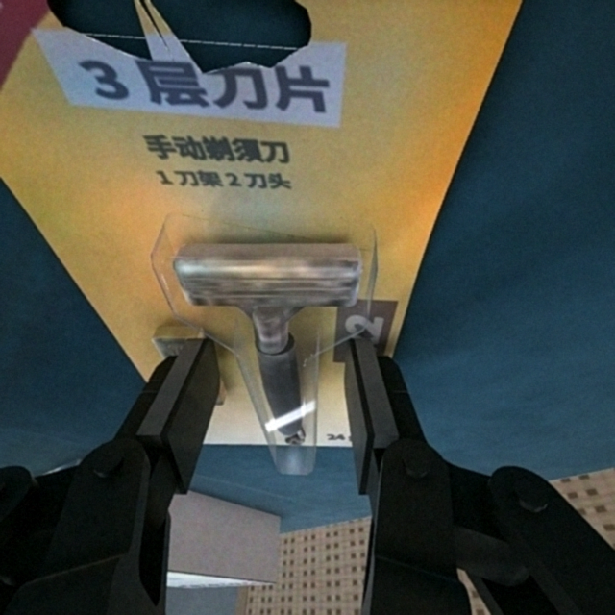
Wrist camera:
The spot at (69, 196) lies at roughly 72 millimeters from the camera.
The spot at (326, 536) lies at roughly 667 millimeters from the camera.
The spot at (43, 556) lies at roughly 61 millimeters from the camera.
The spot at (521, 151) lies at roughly 66 millimeters from the camera.
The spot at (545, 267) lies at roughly 88 millimeters from the camera.
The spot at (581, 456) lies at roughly 185 millimeters from the camera.
